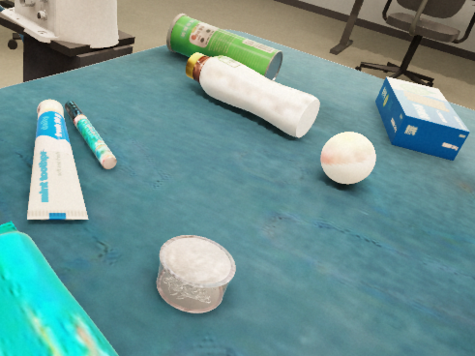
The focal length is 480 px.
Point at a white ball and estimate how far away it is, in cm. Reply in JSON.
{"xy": [342, 166], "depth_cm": 56.1}
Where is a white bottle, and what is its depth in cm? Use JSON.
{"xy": [228, 72], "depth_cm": 70.6}
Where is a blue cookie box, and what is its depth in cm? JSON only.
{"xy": [409, 128], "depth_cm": 71.5}
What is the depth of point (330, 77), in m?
0.974
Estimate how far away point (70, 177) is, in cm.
46.9
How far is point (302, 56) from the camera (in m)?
1.072
